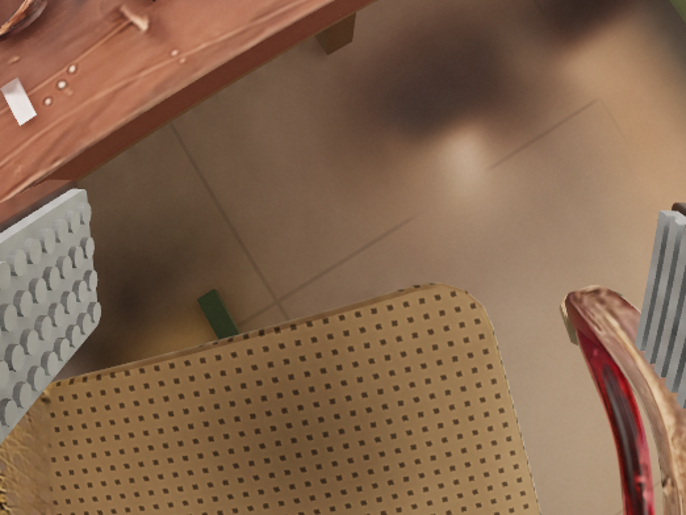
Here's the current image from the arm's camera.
Q1. I'm trying to figure out how much farther back point <30, 104> is than point <87, 221>. Any idea?
A1. 11.0 centimeters

Q2. For the log: distance between point <443, 293> and point <41, 255>?
A2. 42.6 centimeters

Q3. What's the distance between point <30, 104> and point <3, 498>?
A3. 41.4 centimeters

Q4. Tell me the distance from the camera to point <112, 457>.
A4. 47.8 centimeters

Q5. Camera-to-point <200, 503> range?
A5. 47.9 centimeters

Q6. What's the distance from my viewpoint to point <41, 255>?
A6. 7.7 centimeters

Q7. What's the range from the camera to point <3, 498>?
A7. 47.4 centimeters

Q8. Compute the depth of point <443, 293> in camera coordinates.
A8. 48.7 centimeters

